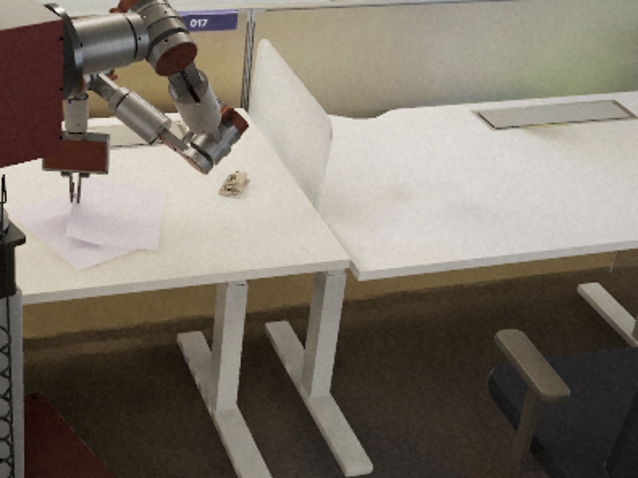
Operator: What is the distance between the camera and the pale lavender sheet near x=118, y=207 (centimetres)?
Robot: 282 centimetres.
Operator: 100 centimetres — is the surface at x=627, y=370 closer than that to the camera? Return a boolean.
Robot: False
Operator: The surface at x=428, y=2 or the surface at x=141, y=223, farther from camera?
Robot: The surface at x=428, y=2.
Operator: Work out how far the surface at x=399, y=427 is from the camera's viewpoint. Answer in centimetres.
Robot: 343 centimetres.
